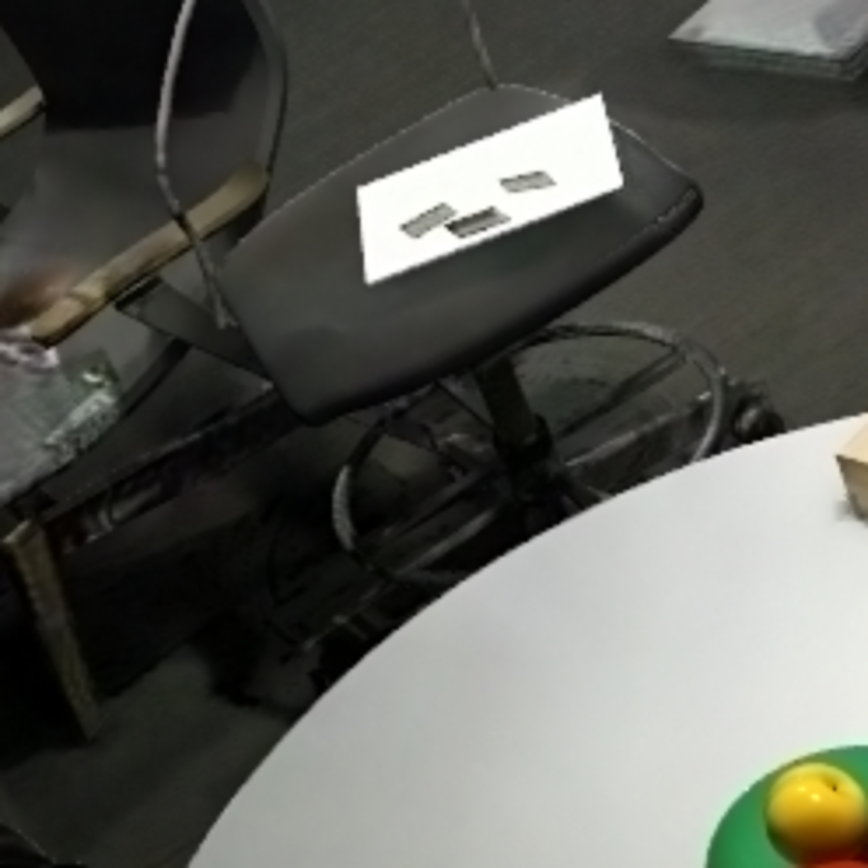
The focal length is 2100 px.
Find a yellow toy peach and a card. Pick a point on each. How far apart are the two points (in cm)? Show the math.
Yellow toy peach: at (824, 813), depth ≈ 117.5 cm
Card: at (502, 201), depth ≈ 230.8 cm
Difference in the image plane ≈ 59.9 cm
Depth difference = 230.8 - 117.5 = 113.3 cm
Total distance = sqrt(difference in the image plane^2 + depth difference^2) = sqrt(59.9^2 + 113.3^2) = 128.2 cm
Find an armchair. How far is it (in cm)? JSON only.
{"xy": [68, 365], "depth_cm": 290.7}
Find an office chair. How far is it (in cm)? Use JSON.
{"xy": [334, 323], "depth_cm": 226.0}
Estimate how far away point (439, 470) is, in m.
3.085
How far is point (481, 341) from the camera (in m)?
2.176
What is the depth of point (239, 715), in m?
2.839
